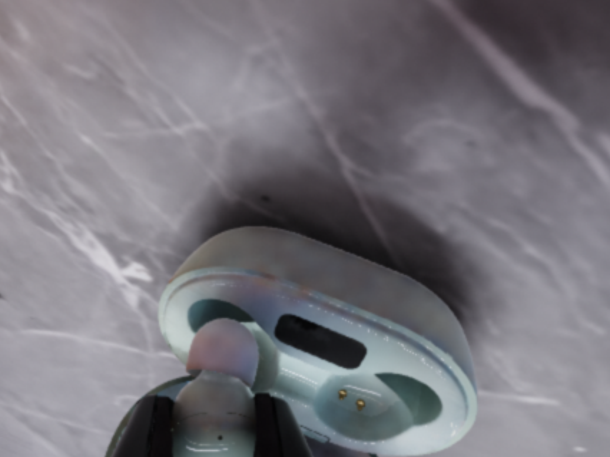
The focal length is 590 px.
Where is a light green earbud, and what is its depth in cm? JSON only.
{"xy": [222, 358], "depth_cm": 9.5}
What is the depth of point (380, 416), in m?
0.115
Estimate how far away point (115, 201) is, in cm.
12.8
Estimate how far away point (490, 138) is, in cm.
9.0
